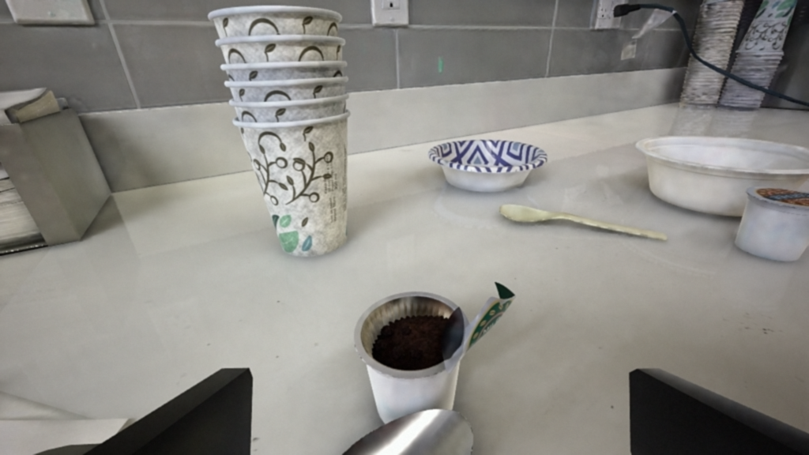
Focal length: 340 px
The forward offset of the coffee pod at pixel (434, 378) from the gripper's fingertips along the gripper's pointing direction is 1.8 in.
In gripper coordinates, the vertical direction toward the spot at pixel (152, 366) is down.
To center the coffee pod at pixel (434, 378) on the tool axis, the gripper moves 0.2 in right and 0.5 in down.
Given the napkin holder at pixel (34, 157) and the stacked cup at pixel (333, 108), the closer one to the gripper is the stacked cup.
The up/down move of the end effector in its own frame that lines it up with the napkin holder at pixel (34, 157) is 4.8 in up.
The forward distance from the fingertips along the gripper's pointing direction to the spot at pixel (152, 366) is 4.1 in.
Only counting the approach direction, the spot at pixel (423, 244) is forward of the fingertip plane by 8.5 in.
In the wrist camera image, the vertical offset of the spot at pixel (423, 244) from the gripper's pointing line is 1.8 in up.
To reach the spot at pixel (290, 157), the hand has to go left.
